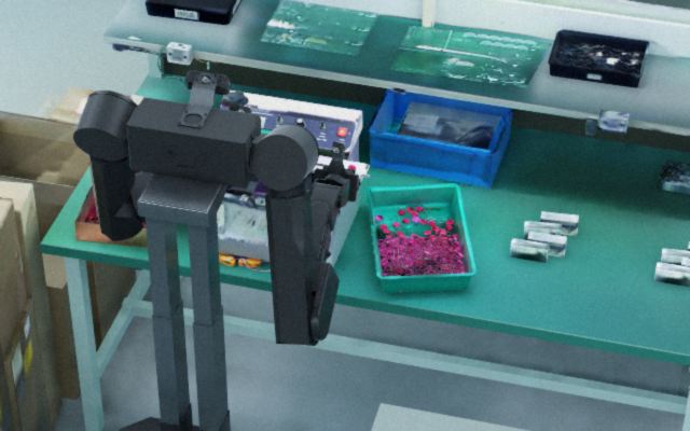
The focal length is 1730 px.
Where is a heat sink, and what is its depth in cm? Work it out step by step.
Location: (550, 218)
Edges: (540, 221), (577, 225)
Size in pixels = sqrt((577 - 540)^2 + (225 - 221)^2) = 37 px
Physical size ≈ 9.4 cm
Distance from the camera = focal length * physical size / size in pixels = 1730 * 9.4 / 37 = 439.5 cm
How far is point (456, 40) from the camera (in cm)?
449.8
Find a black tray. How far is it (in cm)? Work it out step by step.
Location: (592, 72)
Edges: (550, 51), (644, 64)
Size in pixels = sqrt((644 - 550)^2 + (64 - 51)^2) = 95 px
Physical size ≈ 24.5 cm
Distance from the camera = focal length * physical size / size in pixels = 1730 * 24.5 / 95 = 446.2 cm
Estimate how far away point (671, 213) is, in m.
4.423
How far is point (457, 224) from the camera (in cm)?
434.6
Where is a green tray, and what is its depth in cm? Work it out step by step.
Location: (451, 196)
Edges: (373, 243), (468, 231)
Size in pixels = sqrt((468 - 373)^2 + (243 - 231)^2) = 96 px
Physical size ≈ 24.0 cm
Distance from the camera = focal length * physical size / size in pixels = 1730 * 24.0 / 96 = 432.5 cm
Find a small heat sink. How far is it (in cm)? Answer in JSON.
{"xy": [671, 276], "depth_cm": 419.0}
